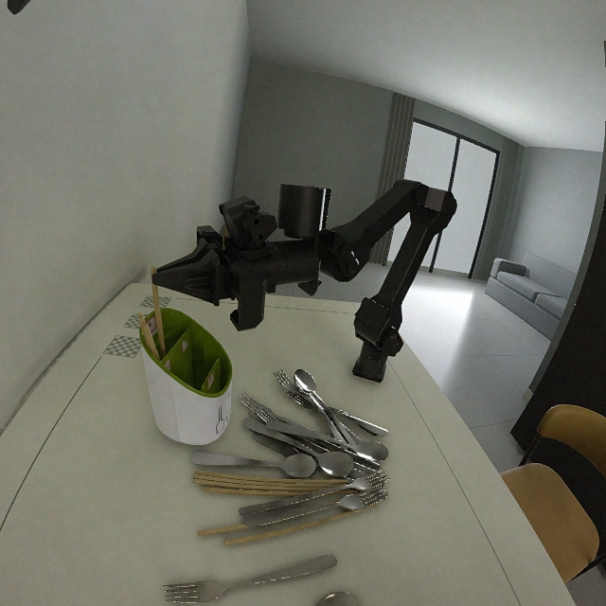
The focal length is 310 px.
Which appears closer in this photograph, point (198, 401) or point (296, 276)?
point (198, 401)

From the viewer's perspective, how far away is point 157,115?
2.717ft

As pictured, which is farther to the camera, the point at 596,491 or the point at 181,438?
the point at 596,491

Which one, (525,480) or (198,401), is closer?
(198,401)

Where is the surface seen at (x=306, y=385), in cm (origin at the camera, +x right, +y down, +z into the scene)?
(0.6, 14.3, 51.6)

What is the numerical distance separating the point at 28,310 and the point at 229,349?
1.347 feet

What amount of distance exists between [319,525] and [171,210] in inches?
51.54

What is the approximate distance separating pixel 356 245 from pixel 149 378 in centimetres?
31.8

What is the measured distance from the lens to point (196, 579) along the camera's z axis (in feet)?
0.691

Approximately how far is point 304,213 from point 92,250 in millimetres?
560

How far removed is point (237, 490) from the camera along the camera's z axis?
0.324m

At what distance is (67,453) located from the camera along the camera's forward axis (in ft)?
0.993

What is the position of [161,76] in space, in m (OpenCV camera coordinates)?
(-0.471, -0.754, 0.751)

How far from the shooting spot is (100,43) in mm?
378

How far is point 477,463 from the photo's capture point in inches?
15.75

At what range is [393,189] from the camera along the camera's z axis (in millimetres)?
466

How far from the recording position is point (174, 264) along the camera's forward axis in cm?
32.6
